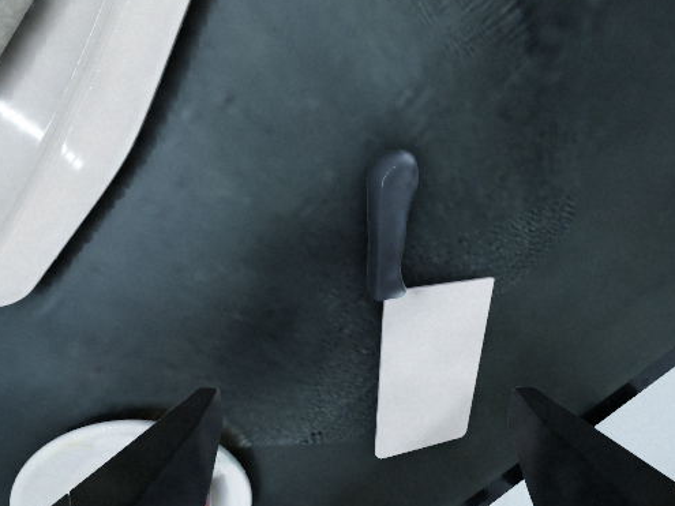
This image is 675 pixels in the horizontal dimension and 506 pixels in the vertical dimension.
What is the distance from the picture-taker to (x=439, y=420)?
217 millimetres

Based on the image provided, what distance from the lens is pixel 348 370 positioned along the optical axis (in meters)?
0.202

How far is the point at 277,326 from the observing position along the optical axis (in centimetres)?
18.6

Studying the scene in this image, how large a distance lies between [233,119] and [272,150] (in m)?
0.016

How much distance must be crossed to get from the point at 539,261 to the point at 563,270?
0.014m

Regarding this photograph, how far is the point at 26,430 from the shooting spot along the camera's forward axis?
0.617ft

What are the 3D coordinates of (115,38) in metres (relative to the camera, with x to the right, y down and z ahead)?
(-0.061, -0.059, 0.125)

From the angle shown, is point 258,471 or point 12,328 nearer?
point 12,328

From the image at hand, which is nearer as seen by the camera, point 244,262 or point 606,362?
point 244,262

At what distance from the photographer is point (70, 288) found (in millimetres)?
166

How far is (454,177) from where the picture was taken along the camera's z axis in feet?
0.563

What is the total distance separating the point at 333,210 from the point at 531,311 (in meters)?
0.105

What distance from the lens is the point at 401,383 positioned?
19.9 cm

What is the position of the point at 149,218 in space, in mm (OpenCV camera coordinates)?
(-66, -12, 160)

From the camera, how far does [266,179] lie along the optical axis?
0.527 feet

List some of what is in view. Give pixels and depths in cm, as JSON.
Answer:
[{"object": "grey handled knife", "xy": [423, 370], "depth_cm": 19.9}]

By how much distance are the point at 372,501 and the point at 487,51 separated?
0.726ft

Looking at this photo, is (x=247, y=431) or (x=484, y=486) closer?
(x=247, y=431)
